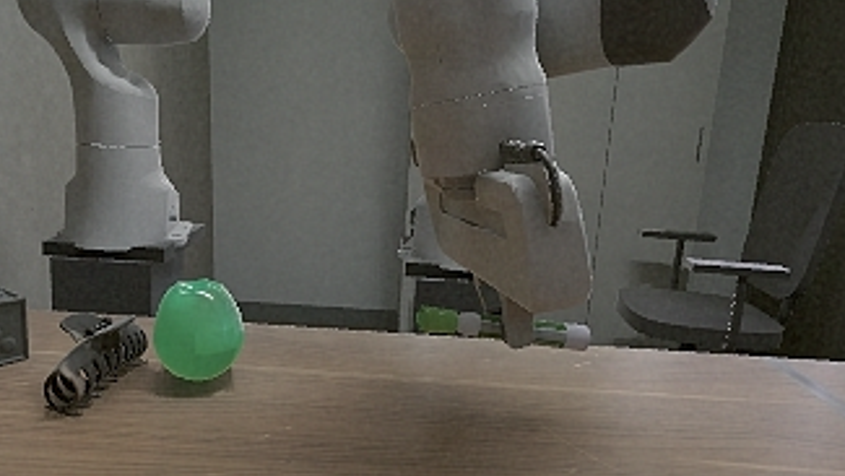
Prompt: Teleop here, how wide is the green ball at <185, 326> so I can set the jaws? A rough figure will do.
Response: 7 centimetres.

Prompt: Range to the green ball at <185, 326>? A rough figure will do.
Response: 47 centimetres.

